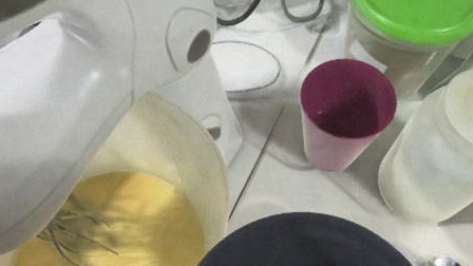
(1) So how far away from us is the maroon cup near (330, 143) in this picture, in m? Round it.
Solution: 0.36
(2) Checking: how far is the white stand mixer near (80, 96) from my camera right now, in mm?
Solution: 220
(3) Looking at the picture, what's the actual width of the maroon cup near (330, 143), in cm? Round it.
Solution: 10
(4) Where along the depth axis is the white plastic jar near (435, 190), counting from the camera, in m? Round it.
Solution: 0.34
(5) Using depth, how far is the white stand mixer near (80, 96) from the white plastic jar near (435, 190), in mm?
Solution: 289
